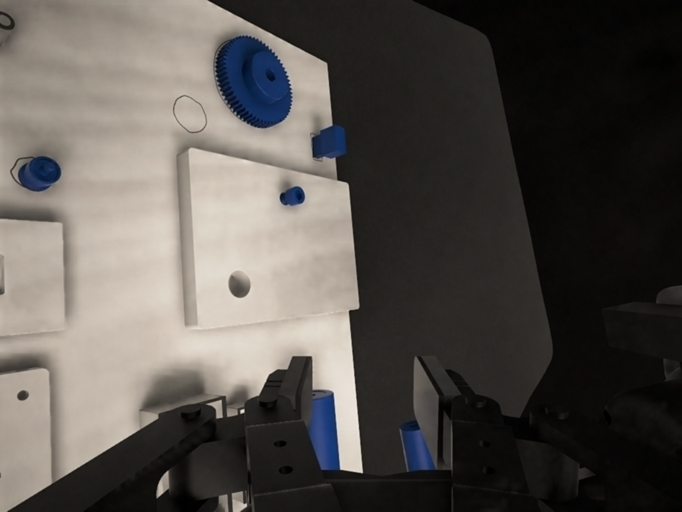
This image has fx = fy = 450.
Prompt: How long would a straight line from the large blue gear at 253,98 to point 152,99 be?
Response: 7.1 cm

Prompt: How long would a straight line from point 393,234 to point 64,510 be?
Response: 40.1 cm

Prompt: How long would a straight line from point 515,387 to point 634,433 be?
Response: 43.9 cm

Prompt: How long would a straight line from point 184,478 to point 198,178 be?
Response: 19.1 cm

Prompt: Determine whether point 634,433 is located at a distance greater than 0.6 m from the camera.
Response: no

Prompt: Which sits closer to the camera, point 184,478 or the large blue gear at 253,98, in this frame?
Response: point 184,478

